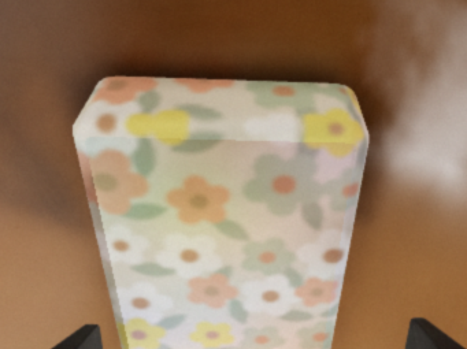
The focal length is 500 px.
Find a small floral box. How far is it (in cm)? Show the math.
Position in the image: (211, 264)
Opposite edges: (93, 223), (352, 223)
Apparent size = 352 - 93 = 259 px
Real size ≈ 5.2 cm
Distance from the camera = focal length * real size / apparent size = 500 * 5.2 / 259 = 10.0 cm
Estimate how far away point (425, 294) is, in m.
0.15
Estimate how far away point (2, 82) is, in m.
0.10
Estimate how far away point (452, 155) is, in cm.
11.8
